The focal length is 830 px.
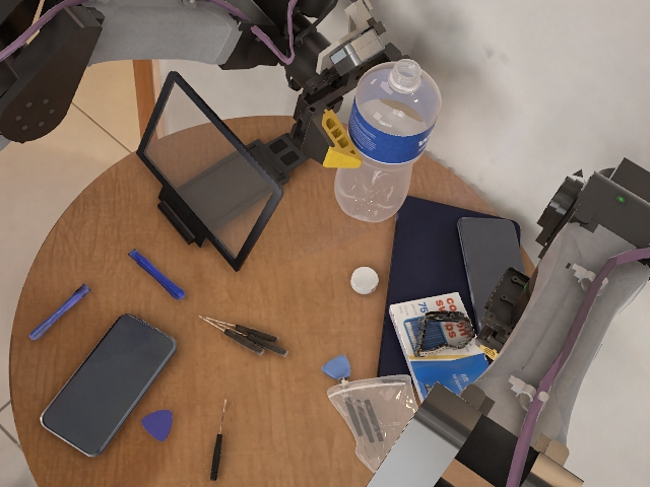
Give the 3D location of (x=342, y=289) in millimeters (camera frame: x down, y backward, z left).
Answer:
(52, -942, -20)

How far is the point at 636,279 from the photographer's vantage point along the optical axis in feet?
1.740

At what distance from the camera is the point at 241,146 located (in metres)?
0.855

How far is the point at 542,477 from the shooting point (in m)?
0.424

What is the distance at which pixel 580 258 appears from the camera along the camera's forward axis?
0.530m

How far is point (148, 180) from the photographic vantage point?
0.982m

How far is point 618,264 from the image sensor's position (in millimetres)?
518

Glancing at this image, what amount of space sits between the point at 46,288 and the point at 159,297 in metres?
0.121

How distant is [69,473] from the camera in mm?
805

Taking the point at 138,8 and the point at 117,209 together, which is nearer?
the point at 138,8

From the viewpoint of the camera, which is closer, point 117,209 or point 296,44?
point 296,44

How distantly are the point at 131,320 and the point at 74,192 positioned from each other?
1.051 meters

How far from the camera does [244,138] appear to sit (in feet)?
3.377

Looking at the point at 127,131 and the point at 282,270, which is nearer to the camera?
the point at 282,270

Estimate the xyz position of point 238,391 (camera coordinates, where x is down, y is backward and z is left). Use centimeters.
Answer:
(15.4, -86.7, 9.0)

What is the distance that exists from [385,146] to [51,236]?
1.274 ft

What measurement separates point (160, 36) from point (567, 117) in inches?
16.49
